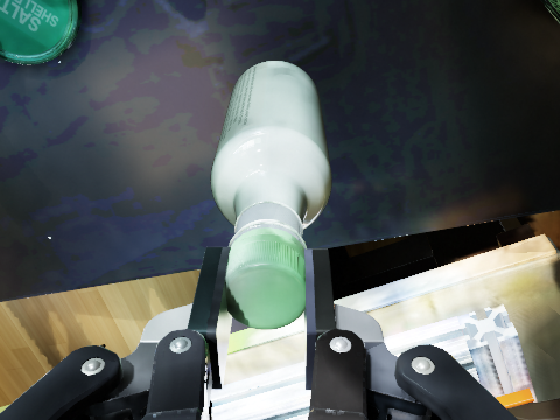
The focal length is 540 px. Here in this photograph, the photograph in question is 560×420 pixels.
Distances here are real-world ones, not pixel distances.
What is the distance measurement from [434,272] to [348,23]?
0.698 ft

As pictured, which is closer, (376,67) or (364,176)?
(376,67)

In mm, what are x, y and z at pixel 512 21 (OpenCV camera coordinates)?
(160, -130, 367)

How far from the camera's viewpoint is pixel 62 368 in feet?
0.393

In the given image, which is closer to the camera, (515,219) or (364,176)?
(364,176)

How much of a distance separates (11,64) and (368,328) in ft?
1.193

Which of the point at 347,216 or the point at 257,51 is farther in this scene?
the point at 347,216

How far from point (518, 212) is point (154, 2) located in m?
0.329

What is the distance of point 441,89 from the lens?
1.290 feet

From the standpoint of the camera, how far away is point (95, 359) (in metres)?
0.121

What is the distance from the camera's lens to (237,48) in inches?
15.07

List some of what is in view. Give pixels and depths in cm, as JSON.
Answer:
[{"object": "green capped bottle", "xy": [268, 110], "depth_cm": 21.5}]

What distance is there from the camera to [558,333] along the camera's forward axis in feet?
1.473

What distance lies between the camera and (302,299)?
6.03 inches

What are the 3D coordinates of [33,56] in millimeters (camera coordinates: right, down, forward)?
(-175, -109, 384)

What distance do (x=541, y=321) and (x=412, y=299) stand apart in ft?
0.368

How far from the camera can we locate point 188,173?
0.436 metres

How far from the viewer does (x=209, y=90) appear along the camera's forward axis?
0.399 meters
